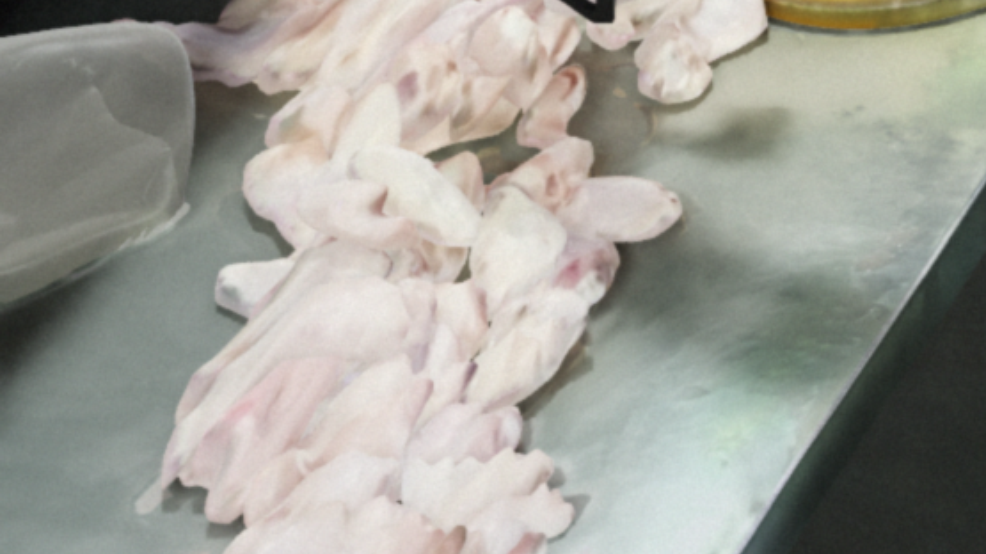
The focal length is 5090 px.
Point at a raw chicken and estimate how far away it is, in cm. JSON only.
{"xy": [326, 208], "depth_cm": 279.9}
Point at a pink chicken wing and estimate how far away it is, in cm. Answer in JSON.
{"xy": [636, 212], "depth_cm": 286.1}
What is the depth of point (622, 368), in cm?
277.9
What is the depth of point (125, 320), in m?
2.928
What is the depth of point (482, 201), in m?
2.875
